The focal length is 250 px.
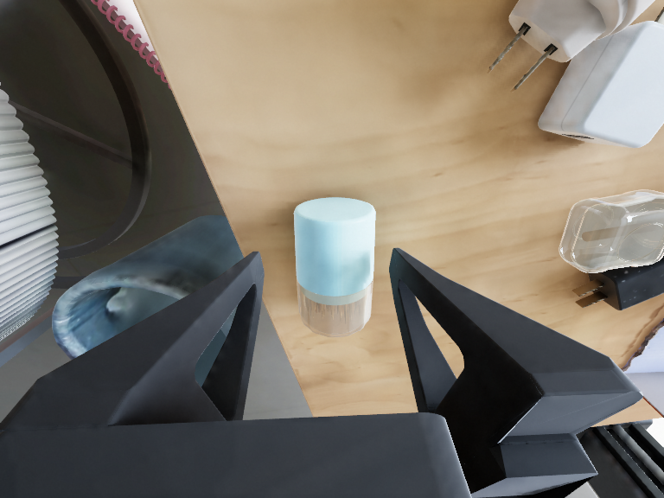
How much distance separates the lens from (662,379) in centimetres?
22.1

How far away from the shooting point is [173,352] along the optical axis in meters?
0.052

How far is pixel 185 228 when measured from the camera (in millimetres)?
458

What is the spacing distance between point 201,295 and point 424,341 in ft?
0.263

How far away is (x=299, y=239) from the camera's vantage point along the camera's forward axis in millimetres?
119

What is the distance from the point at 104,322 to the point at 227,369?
0.448m

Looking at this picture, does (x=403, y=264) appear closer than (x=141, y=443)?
No

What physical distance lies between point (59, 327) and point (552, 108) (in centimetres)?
52.9

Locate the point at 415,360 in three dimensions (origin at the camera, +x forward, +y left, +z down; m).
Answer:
(0.093, -0.031, 0.042)

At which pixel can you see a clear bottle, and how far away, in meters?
(635, 218), 0.125 meters

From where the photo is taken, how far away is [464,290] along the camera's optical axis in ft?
0.237

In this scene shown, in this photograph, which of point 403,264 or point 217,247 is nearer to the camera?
point 403,264

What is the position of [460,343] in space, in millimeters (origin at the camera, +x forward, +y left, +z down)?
(63, -32, 24)

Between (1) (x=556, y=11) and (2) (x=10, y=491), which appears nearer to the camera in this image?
(2) (x=10, y=491)

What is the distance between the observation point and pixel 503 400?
0.049 metres

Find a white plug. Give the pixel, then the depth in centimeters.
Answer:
(578, 29), 8.6 centimeters

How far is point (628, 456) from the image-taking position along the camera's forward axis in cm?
43.5

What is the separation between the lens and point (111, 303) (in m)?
0.406

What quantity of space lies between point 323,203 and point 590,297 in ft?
0.635

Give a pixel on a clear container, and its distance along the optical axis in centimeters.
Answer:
(330, 224), 10.7 centimeters
